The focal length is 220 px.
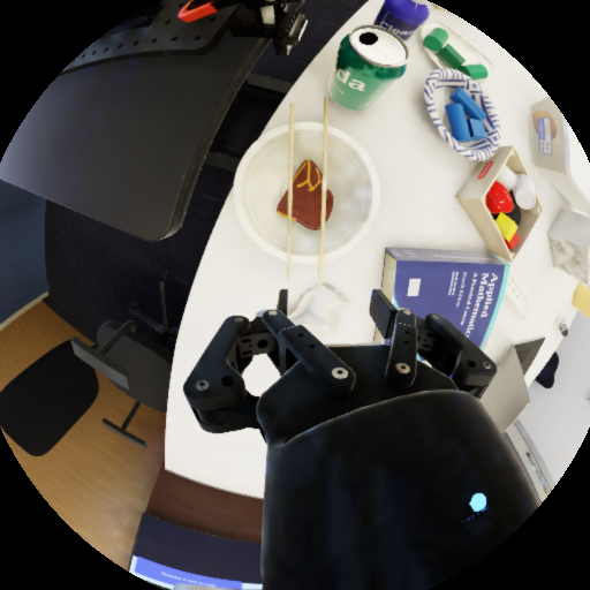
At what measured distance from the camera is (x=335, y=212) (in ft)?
0.874

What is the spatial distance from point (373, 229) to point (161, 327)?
1.235 m

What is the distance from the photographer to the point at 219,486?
0.792 m

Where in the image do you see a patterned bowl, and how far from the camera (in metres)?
(486, 148), 0.187 metres

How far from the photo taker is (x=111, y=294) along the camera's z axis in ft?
3.801

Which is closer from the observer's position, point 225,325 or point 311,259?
point 225,325

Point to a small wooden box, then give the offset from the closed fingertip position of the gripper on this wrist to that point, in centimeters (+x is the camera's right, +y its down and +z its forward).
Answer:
[477,183], offset (23.2, -15.9, 3.9)

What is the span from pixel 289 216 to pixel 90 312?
1919mm

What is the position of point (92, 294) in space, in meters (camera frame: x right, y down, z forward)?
(-1.489, -0.004, 1.163)

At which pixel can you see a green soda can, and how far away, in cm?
[369,54], 10.0 cm

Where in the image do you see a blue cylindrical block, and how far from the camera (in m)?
[459, 130], 0.187 m

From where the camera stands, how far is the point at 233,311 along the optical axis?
34.1 centimetres

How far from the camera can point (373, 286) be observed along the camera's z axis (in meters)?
0.319

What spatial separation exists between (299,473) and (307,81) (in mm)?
355

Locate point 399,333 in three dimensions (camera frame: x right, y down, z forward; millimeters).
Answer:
(49, 18, 96)

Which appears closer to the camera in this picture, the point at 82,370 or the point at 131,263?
the point at 82,370

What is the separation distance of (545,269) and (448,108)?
0.453m

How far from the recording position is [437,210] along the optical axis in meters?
0.265

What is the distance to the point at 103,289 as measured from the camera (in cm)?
114.5

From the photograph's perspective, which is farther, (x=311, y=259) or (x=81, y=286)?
(x=81, y=286)

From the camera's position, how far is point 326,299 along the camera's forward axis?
0.310m
